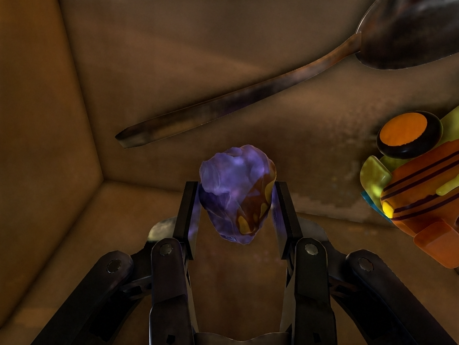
**Question:** Is the silver spoon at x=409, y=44 further left than the gripper is? Reply YES or NO.
**Answer:** NO.

**Question:** Tell me the distance from the viewpoint to the silver spoon.
**Answer:** Approximately 94 mm.

